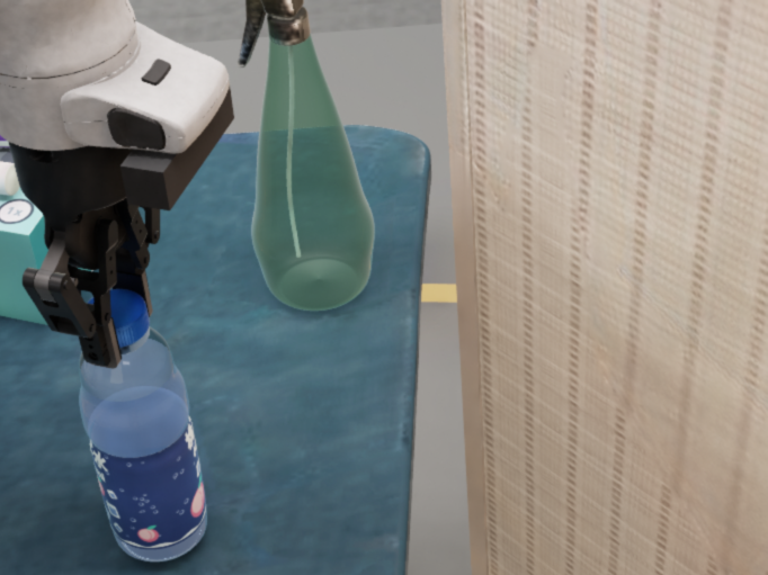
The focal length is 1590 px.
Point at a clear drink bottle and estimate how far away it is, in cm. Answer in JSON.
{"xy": [153, 414], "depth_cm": 100.4}
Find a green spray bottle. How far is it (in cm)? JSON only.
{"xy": [327, 231], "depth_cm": 122.6}
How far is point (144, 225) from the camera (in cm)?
96.4
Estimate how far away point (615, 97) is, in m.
1.31
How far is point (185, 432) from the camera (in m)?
1.04
